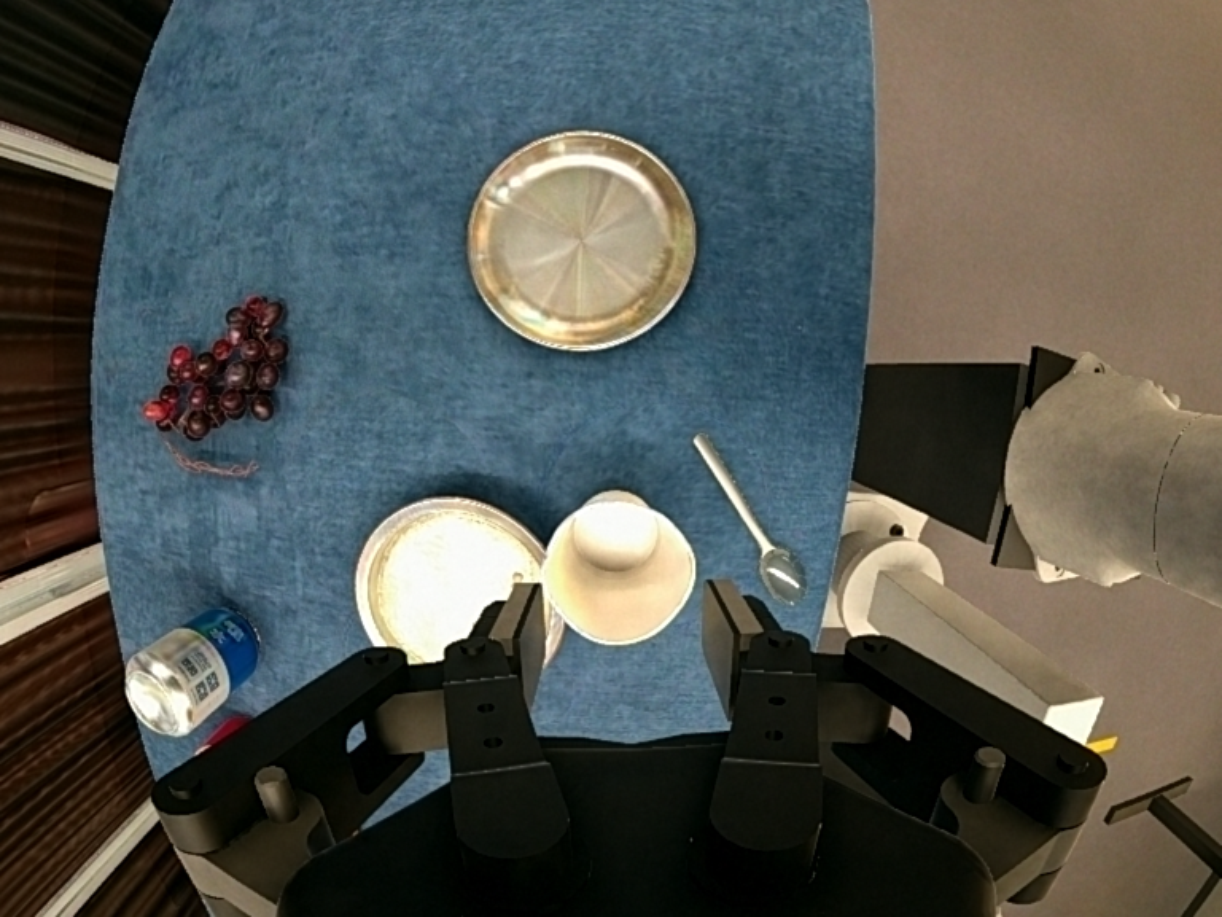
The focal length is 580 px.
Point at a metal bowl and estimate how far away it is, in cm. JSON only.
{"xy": [376, 628], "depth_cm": 34.3}
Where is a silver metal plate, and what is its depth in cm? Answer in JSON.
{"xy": [602, 249], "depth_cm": 34.6}
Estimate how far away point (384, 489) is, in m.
0.367
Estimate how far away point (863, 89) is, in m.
0.328
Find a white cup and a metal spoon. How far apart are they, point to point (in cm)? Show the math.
White cup: at (619, 548), depth ≈ 36.8 cm
Metal spoon: at (790, 586), depth ≈ 37.6 cm
Offset in the image plane ≈ 11.9 cm
Depth offset = 37.6 - 36.8 = 0.8 cm
Total distance = √(offset in the image plane² + depth offset²) = √(11.9² + 0.8²) = 11.9 cm
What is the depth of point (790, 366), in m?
0.357
